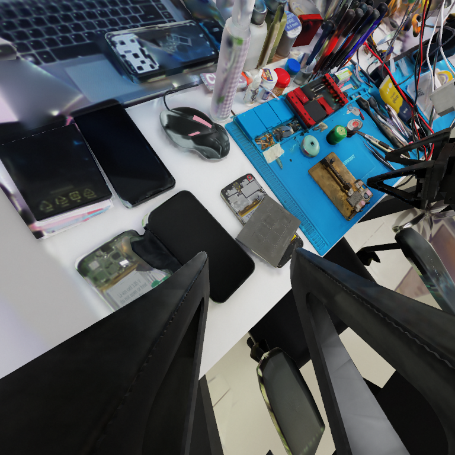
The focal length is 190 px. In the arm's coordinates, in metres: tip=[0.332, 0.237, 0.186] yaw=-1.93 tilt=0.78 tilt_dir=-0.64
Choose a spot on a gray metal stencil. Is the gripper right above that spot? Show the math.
Gray metal stencil: pixel (262, 227)
Going straight down, the gripper lands at: (203, 268)
Offset right in the image ≈ 0.089 m
Offset up in the image ≈ 0.063 m
Image right, in the arm's axes = (cos(yaw), sin(yaw)) = (cos(-1.93), sin(-1.93)) = (-0.352, -0.936)
Image up, in the arm's axes = (-sin(yaw), cos(yaw)) = (0.936, -0.352)
Move = offset right × image right + offset up × image up = 0.089 × (-0.352, -0.936) + 0.063 × (0.936, -0.352) = (0.028, -0.105) m
New position = tip + move = (0.332, 0.237) + (0.028, -0.105) = (0.360, 0.132) m
Length of the move = √(0.028² + (-0.105)²) = 0.109 m
Lined up (within 0.02 m)? 0.109 ≥ 0.02, so no
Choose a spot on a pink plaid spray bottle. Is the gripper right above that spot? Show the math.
Pink plaid spray bottle: pixel (237, 53)
Going straight down, the gripper lands at: (203, 268)
Offset right in the image ≈ 0.020 m
Offset up in the image ≈ 0.256 m
Image right, in the arm's axes = (cos(yaw), sin(yaw)) = (cos(-1.93), sin(-1.93)) = (-0.352, -0.936)
Image up, in the arm's axes = (-sin(yaw), cos(yaw)) = (0.936, -0.352)
Move = offset right × image right + offset up × image up = 0.020 × (-0.352, -0.936) + 0.256 × (0.936, -0.352) = (0.233, -0.109) m
New position = tip + move = (0.332, 0.237) + (0.233, -0.109) = (0.565, 0.128) m
Length of the move = √(0.233² + (-0.109)²) = 0.257 m
Lined up (within 0.02 m)? 0.257 ≥ 0.02, so no
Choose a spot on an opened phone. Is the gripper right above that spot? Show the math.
Opened phone: pixel (184, 41)
Going straight down, the gripper lands at: (203, 268)
Offset right in the image ≈ -0.049 m
Offset up in the image ≈ 0.380 m
Image right, in the arm's axes = (cos(yaw), sin(yaw)) = (cos(-1.93), sin(-1.93)) = (-0.352, -0.936)
Image up, in the arm's axes = (-sin(yaw), cos(yaw)) = (0.936, -0.352)
Move = offset right × image right + offset up × image up = -0.049 × (-0.352, -0.936) + 0.380 × (0.936, -0.352) = (0.373, -0.088) m
New position = tip + move = (0.332, 0.237) + (0.373, -0.088) = (0.705, 0.149) m
Length of the move = √(0.373² + (-0.088)²) = 0.383 m
Lined up (within 0.02 m)? 0.383 ≥ 0.02, so no
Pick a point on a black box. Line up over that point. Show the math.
Black box: pixel (41, 166)
Going straight down, the gripper lands at: (203, 268)
Offset right in the image ≈ -0.202 m
Offset up in the image ≈ 0.120 m
Image right, in the arm's axes = (cos(yaw), sin(yaw)) = (cos(-1.93), sin(-1.93)) = (-0.352, -0.936)
Image up, in the arm's axes = (-sin(yaw), cos(yaw)) = (0.936, -0.352)
Move = offset right × image right + offset up × image up = -0.202 × (-0.352, -0.936) + 0.120 × (0.936, -0.352) = (0.183, 0.147) m
New position = tip + move = (0.332, 0.237) + (0.183, 0.147) = (0.515, 0.384) m
Length of the move = √(0.183² + 0.147²) = 0.235 m
Lined up already (within 0.02 m)? 0.235 ≥ 0.02, so no
